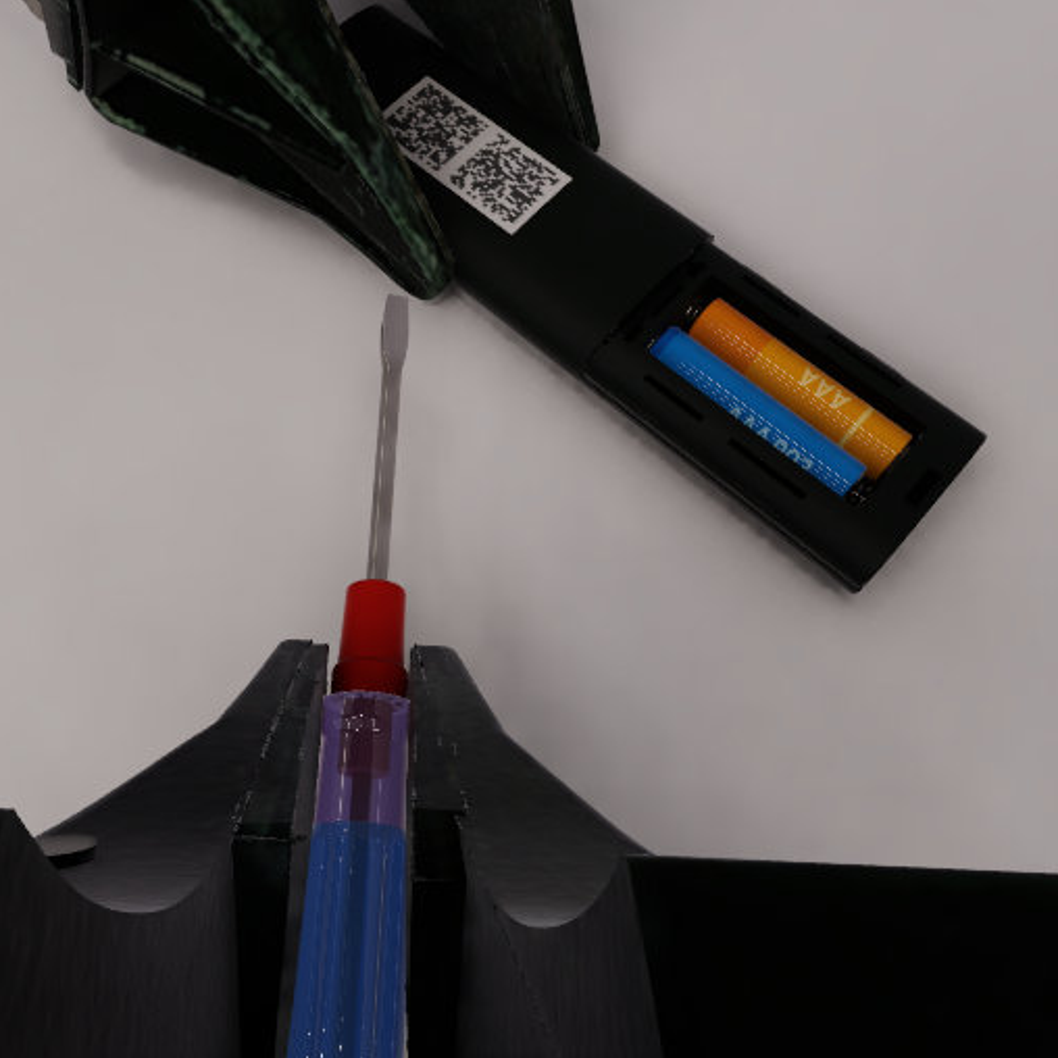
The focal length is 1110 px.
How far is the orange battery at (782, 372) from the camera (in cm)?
19.8
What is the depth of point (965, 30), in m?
0.253
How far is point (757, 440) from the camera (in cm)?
19.6
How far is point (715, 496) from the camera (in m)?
0.207
